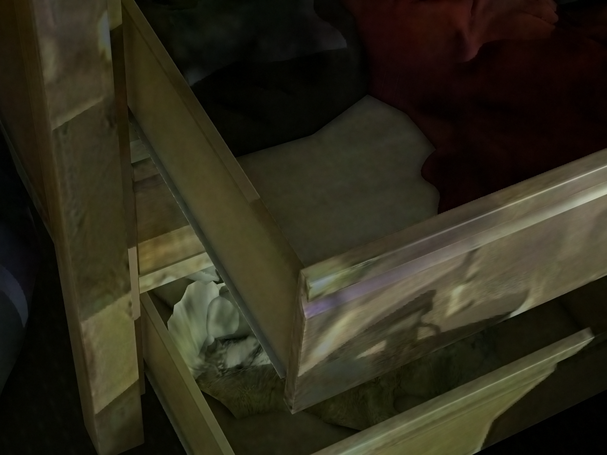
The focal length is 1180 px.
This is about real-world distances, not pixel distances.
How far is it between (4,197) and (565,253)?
2.564 feet

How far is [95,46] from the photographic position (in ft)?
3.33

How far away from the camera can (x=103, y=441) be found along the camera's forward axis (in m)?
1.55

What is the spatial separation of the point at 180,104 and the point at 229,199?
10.2 centimetres

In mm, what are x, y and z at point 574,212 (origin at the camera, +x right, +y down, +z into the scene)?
(233, -13, 1017)

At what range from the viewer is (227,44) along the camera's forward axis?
1.19m

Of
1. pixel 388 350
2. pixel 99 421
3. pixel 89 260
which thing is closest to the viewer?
pixel 388 350

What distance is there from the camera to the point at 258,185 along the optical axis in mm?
1166

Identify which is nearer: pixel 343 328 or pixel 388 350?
pixel 343 328

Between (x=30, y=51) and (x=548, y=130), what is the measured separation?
50.3cm

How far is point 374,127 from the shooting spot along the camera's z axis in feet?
4.02

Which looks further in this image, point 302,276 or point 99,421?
point 99,421

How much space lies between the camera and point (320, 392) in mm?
1040

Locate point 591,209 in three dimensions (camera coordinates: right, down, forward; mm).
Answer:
(251, -16, 1030)

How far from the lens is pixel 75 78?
1.03 meters

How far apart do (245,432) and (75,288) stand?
390 millimetres

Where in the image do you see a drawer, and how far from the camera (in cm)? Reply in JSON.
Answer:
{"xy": [325, 280], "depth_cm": 89.2}

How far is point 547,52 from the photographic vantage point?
116.5cm
